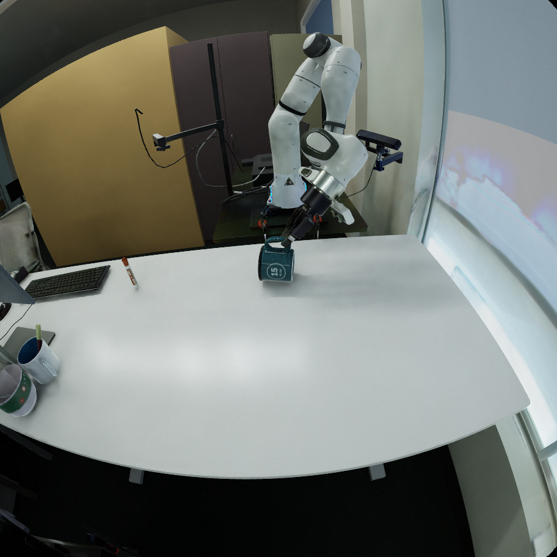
**Of the white mug at (42, 369) and the keyboard at (74, 284), which one is farther from the camera?**
the keyboard

**Which is nearer in depth, the dark teal mug at (271, 262) or the point at (225, 216)?**
the dark teal mug at (271, 262)

**whats closer to the camera the point at (259, 95) or the green soup mug at (25, 392)**
the green soup mug at (25, 392)

**The point at (390, 424) vs the point at (203, 104), which is nearer the lens?**
the point at (390, 424)

**Range to the point at (160, 339)?**
63.4 centimetres

**How far is it from the green soup mug at (25, 392) over to the keyboard at (74, 284)?**
50.6 centimetres

**If I'm looking through this camera, how far away is the point at (254, 110)?**
187.7 centimetres

**From this vantage point, how far off is the point at (275, 97)?**
181.5 centimetres

